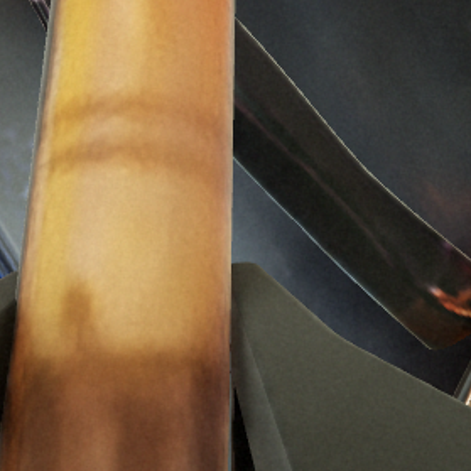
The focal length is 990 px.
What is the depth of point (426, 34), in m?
0.329
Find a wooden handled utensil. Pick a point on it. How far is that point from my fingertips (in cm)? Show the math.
Where the fingertips would meet: at (145, 311), depth ≈ 11.4 cm
Wooden handled utensil: at (157, 309), depth ≈ 8.4 cm
Ahead = object depth − fingertip depth = 8.4 − 11.4 = -3.0 cm
Right of the fingertips ≈ 0.3 cm
Down from the fingertips ≈ -0.3 cm
Distance = √(ahead² + right² + down²) = √((-3.0)² + 0.3² + (-0.3)²) = 3.0 cm
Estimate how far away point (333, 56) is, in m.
0.330
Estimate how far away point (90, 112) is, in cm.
9.2
